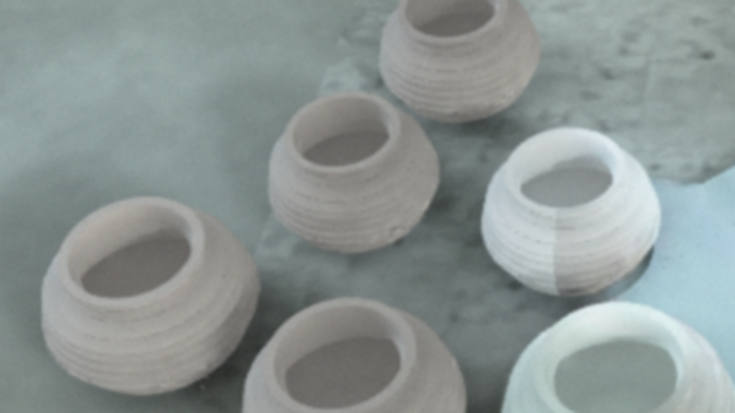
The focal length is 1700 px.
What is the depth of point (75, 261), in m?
0.933
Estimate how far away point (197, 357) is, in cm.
91.9
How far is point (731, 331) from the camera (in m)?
0.939
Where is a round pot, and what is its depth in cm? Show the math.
Position in the image: (143, 326)
Edges: (102, 388), (193, 207)
Apparent size = √((193 - 102)² + (388 - 207)²) = 203 px
True size ≈ 11.1 cm
Depth = focal length × true size / apparent size = 1700 × 11.1 / 203 = 93.0 cm
